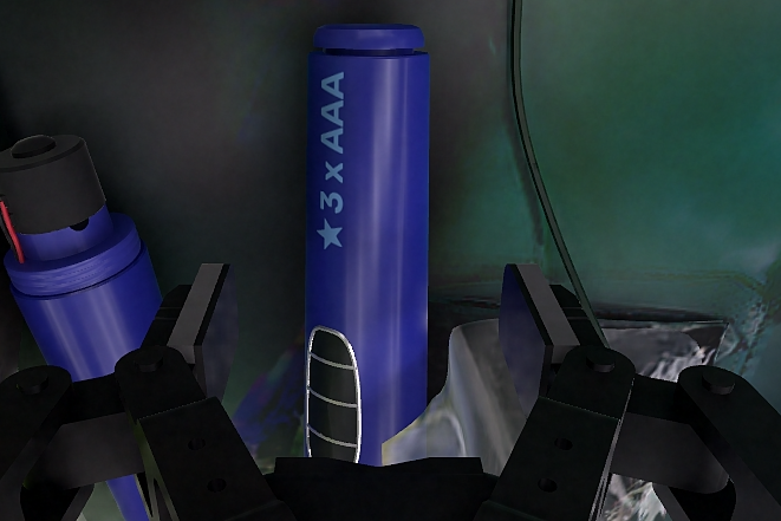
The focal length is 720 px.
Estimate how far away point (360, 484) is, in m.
0.102
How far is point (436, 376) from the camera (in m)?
0.246
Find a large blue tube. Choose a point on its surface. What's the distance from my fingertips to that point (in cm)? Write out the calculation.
Where the fingertips would meet: at (369, 300), depth ≈ 17.1 cm
Large blue tube: at (351, 384), depth ≈ 20.3 cm
Ahead = object depth - fingertip depth = 20.3 - 17.1 = 3.2 cm
Right of the fingertips ≈ -0.4 cm
Down from the fingertips ≈ 2.6 cm
Total distance = √(ahead² + right² + down²) = √(3.2² + (-0.4)² + 2.6²) = 4.1 cm
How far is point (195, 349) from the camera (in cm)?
13.4
